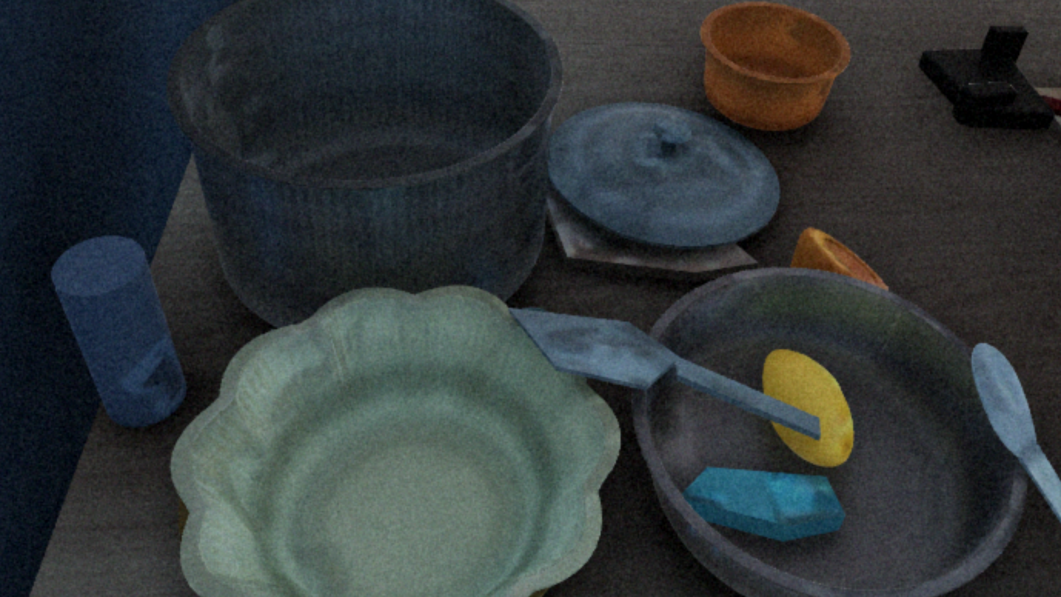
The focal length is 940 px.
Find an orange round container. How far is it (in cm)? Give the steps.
Location: (759, 85)
Endpoints: (705, 66), (846, 66)
Size in pixels = 846 − 705 = 141 px
True size ≈ 6.0 cm
Depth = focal length × true size / size in pixels = 940 × 6.0 / 141 = 40.0 cm
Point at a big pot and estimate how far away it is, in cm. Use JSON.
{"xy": [336, 114], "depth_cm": 36.8}
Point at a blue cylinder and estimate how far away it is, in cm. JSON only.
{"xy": [110, 316], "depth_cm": 24.3}
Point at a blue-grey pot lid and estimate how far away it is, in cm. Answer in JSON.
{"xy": [649, 183], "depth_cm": 35.4}
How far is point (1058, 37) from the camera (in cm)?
50.4
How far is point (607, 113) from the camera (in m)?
0.398
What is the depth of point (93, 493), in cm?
25.6
